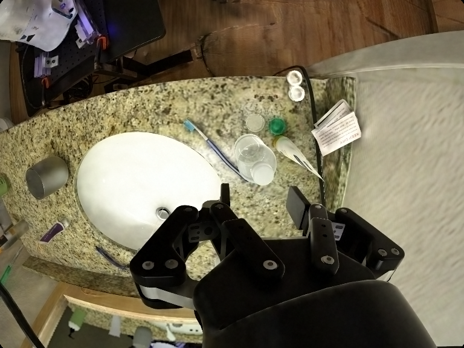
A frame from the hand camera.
In the left-right direction, how far is the white tube at (290, 150) from the fingers? (in cm) Digits only. Use signs: + is right.
7.0

In the approach direction, what's the distance between the fingertips and the clear plastic bottle at (252, 152)? (in cm) Digits only.
11.6

Project the fingertip-to-white tube at (290, 150) vector onto the approach axis: how long is it? (in cm) Digits only.
12.5

How far must the arm move sideways so the gripper is aligned with the point at (348, 138)? (in cm) Digits only. Positive means right.
18.5

What left/right and up/down correction puts the point at (324, 204) dead ahead of the jaws? (in cm) Digits only. Count right and up as positive.
[13.3, -7.5]

What do the fingertips have to move, sideways, up/down and forward/back, to reach the point at (334, 133)? (in cm) Digits only. Count right and up and forward as positive.
[15.9, 3.5, 15.1]

